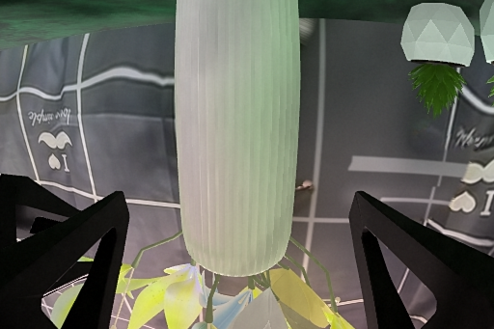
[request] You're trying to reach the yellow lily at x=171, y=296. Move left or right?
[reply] It's left for the yellow lily at x=171, y=296.
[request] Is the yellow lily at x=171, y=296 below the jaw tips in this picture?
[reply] Yes.
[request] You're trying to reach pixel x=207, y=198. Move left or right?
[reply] It's left for pixel x=207, y=198.
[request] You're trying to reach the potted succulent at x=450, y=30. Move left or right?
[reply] It's right for the potted succulent at x=450, y=30.
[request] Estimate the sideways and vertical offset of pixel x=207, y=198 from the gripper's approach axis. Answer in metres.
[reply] Move the gripper 0.016 m left and 0.031 m down.
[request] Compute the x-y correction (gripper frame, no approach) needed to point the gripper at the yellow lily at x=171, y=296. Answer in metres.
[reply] Shift 0.056 m left and 0.163 m down.
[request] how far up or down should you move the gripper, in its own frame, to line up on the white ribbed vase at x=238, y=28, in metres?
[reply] You'd move 0.055 m up.
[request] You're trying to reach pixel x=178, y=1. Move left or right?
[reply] It's left for pixel x=178, y=1.
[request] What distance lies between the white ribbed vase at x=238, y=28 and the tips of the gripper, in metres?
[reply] It measures 0.082 m.
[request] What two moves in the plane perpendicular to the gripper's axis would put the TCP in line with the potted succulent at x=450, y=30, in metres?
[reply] Move 0.142 m right and 0.063 m up.
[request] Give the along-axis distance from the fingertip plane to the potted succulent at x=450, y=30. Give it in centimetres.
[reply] Something like 9.2 cm.
